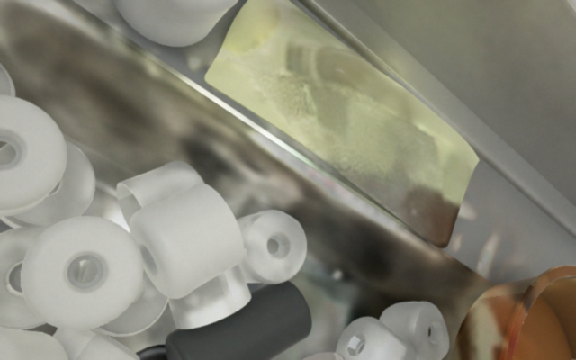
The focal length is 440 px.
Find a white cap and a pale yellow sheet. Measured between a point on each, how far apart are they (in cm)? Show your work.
White cap: at (191, 229), depth: about 24.4 cm
Pale yellow sheet: at (382, 154), depth: about 24.7 cm
Offset in the image plane: about 11.5 cm
Depth offset = 24.7 - 24.4 = 0.3 cm
Straight-line distance = sqrt(offset in the image plane^2 + depth offset^2) = sqrt(11.5^2 + 0.3^2) = 11.5 cm
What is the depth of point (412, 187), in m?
0.261
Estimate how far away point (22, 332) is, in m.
0.231
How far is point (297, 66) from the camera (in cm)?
24.7
